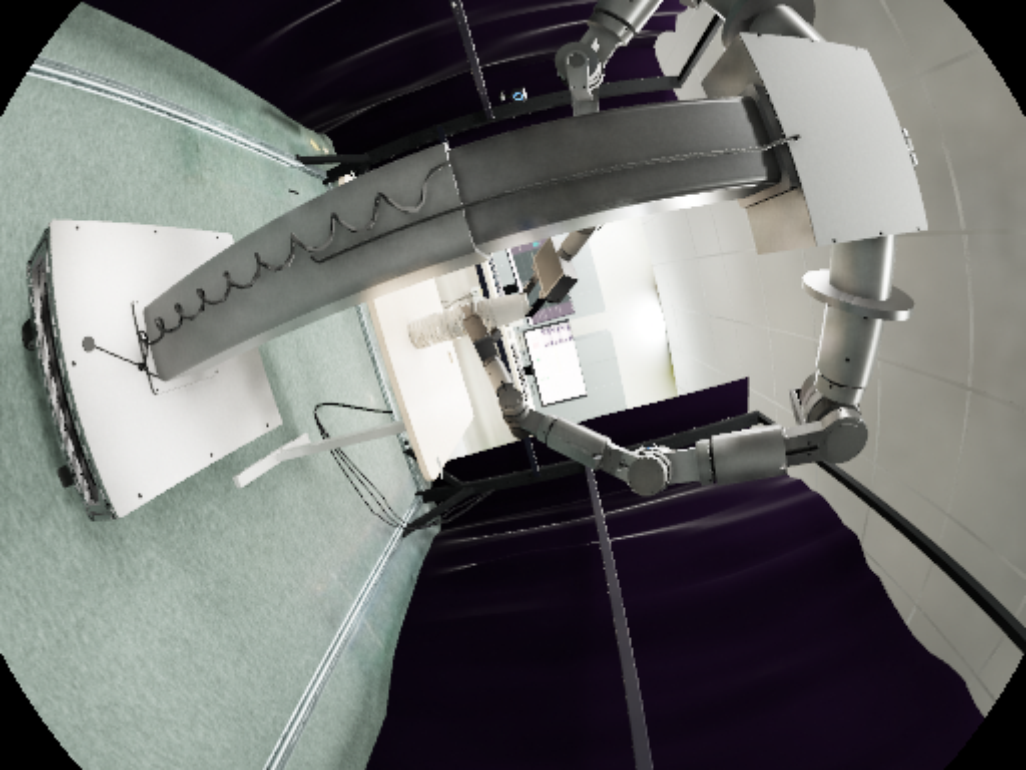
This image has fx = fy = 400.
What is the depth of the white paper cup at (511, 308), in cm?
104.2
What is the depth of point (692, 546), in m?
1.59
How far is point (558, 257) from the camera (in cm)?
89.7
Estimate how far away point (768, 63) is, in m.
0.34
